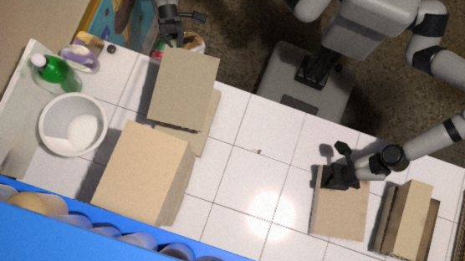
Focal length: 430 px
[request] Verify: width of the box at <181, 77> > 0.3 m?
[reply] No
[request] How far back from the lens is the white round container?
[reply] Approximately 1.39 m
[request] The white round container width?
[reply] Approximately 0.19 m
[request] Say how far the box at <181, 77> is from the white round container at <73, 120>.
[reply] Approximately 0.42 m
